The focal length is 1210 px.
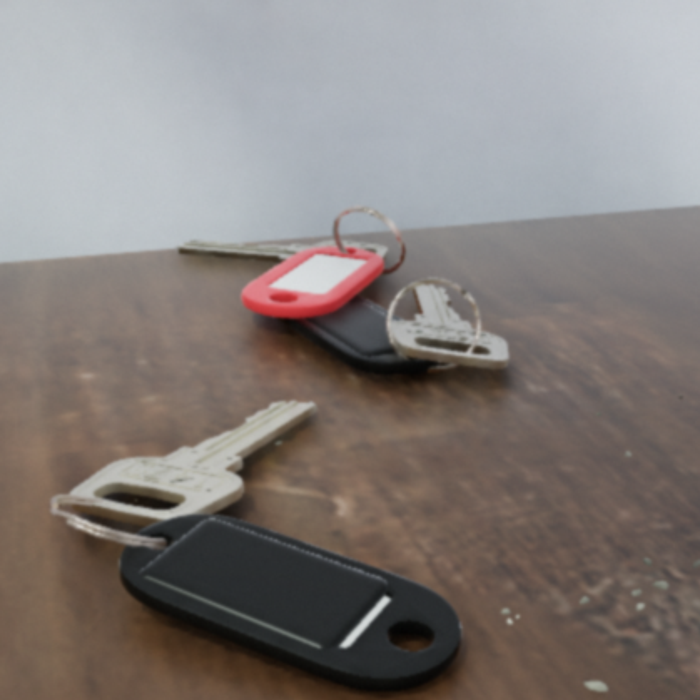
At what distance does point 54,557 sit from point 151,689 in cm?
3.6

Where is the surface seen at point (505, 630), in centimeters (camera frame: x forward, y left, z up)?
(15.8, -2.1, -3.7)

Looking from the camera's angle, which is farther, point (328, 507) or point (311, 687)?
point (328, 507)

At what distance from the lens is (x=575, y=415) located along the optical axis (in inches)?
8.67

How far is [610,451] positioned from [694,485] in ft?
0.055

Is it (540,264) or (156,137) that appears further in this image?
(156,137)

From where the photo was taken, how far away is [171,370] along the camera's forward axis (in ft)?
0.788

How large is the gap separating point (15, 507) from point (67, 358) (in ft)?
0.199

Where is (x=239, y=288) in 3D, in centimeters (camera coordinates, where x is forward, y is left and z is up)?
(28.5, 2.6, 1.4)

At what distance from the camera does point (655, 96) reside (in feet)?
1.409

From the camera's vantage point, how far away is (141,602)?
158mm

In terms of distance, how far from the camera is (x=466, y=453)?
20.6cm

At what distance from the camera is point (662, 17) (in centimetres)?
42.0

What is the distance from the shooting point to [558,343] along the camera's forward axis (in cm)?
25.3

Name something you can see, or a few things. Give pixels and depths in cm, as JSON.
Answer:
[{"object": "key", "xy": [306, 274], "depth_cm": 27.6}]

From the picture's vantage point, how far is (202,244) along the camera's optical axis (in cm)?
30.8

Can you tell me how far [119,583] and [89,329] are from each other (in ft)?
0.331

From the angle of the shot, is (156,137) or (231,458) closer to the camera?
(231,458)
